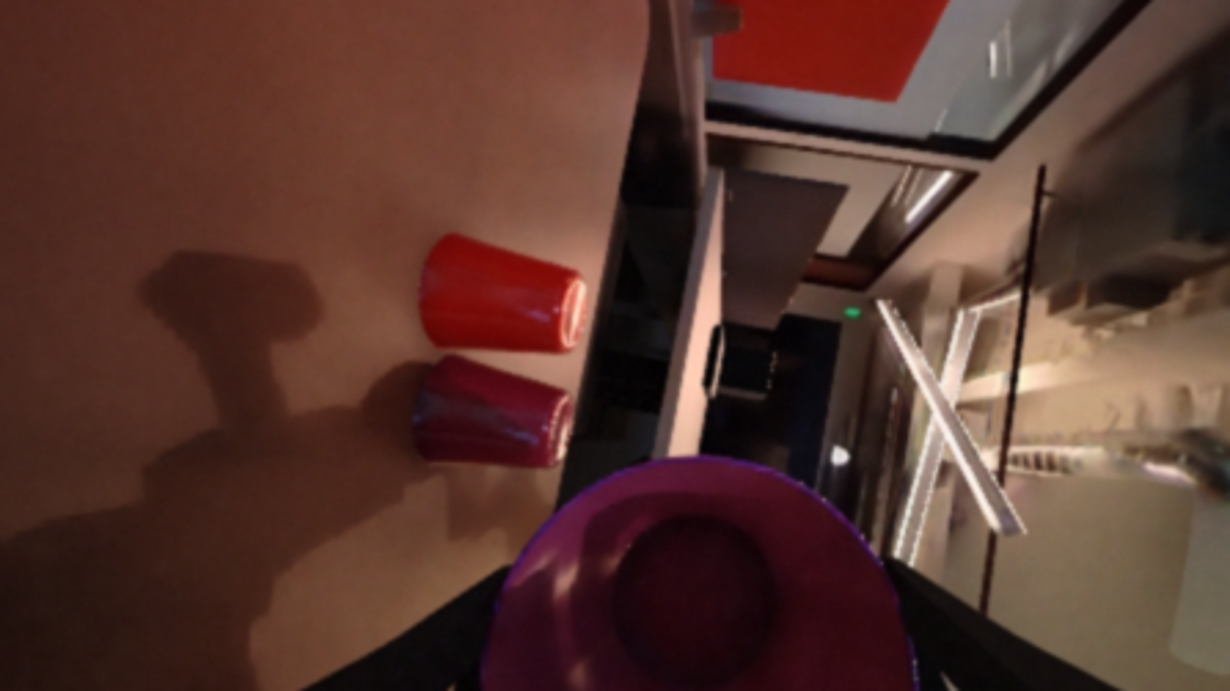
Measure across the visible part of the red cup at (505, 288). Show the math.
Actual size ≈ 6.4 cm
Edge pixels: (486, 351), (517, 253)
Apparent size = √((517 - 486)² + (351 - 253)²) = 103 px
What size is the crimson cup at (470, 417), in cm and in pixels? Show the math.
Actual size ≈ 9.8 cm
Edge pixels: (415, 399), (566, 449)
Apparent size = √((566 - 415)² + (449 - 399)²) = 159 px
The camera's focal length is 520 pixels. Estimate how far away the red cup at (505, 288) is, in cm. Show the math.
Distance from the camera = focal length × actual size / apparent size = 520 × 6.4 / 103 = 32.3 cm
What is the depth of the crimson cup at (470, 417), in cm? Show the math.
Distance from the camera = focal length × actual size / apparent size = 520 × 9.8 / 159 = 32.1 cm
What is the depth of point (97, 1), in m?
0.143
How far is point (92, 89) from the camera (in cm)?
14.5
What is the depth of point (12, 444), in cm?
14.1
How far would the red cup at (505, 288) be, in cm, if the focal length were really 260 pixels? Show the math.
Distance from the camera = focal length × actual size / apparent size = 260 × 6.4 / 103 = 16.2 cm
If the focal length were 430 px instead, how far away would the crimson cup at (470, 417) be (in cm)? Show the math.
Distance from the camera = focal length × actual size / apparent size = 430 × 9.8 / 159 = 26.5 cm
